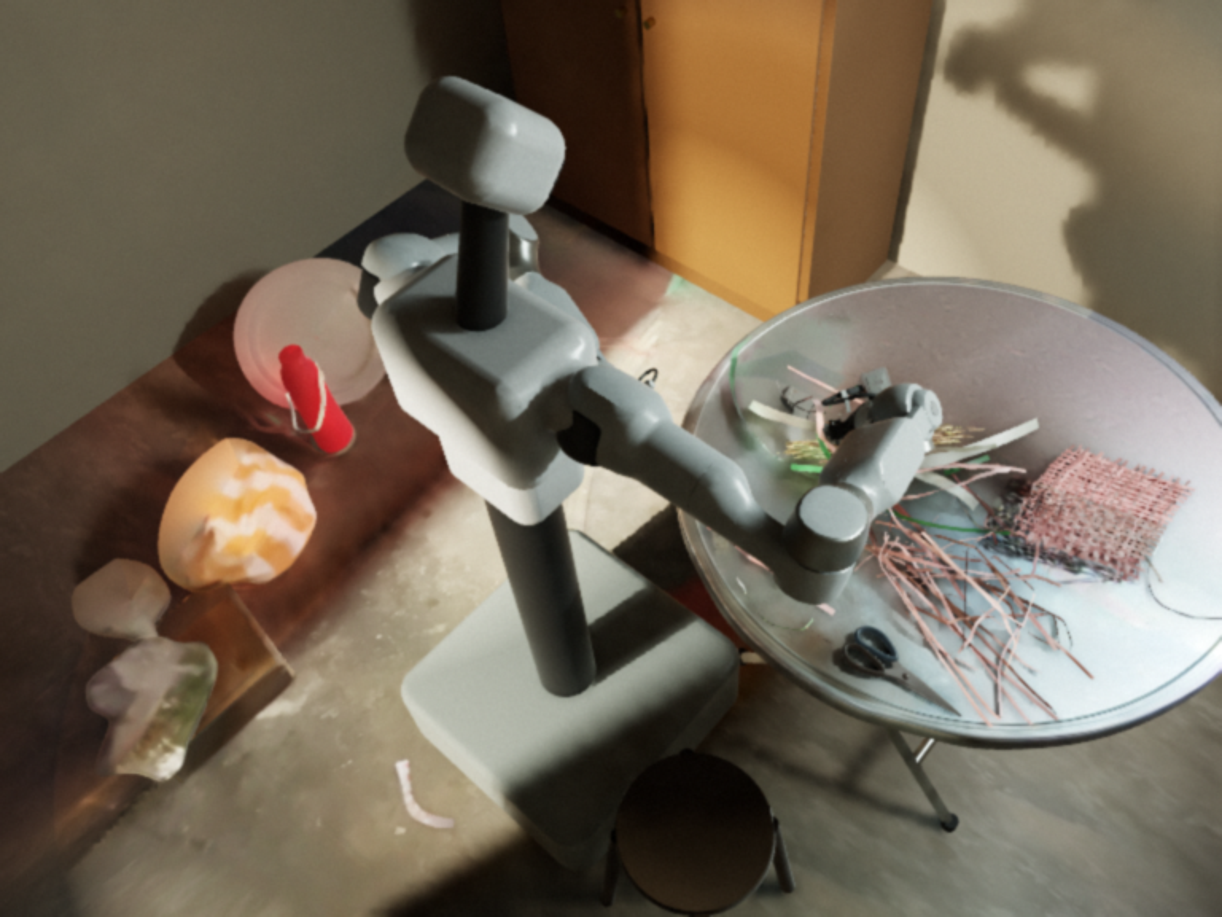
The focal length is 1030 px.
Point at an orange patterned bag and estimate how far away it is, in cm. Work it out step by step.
Position in the image: (245, 499)
Endpoints: (175, 488), (294, 562)
Size in the image = √((294 - 175)² + (562 - 488)²) = 140 px
Actual size ≈ 37.7 cm
Depth = focal length × actual size / size in the image = 1030 × 37.7 / 140 = 277.4 cm
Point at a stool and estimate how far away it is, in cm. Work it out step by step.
Position in the image: (678, 836)
Endpoints: (614, 824), (784, 843)
Size in the image = √((784 - 614)² + (843 - 824)²) = 171 px
Actual size ≈ 32.9 cm
Depth = focal length × actual size / size in the image = 1030 × 32.9 / 171 = 198.2 cm
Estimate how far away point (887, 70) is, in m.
2.70
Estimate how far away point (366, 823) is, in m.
2.41
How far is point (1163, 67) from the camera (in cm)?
241.1
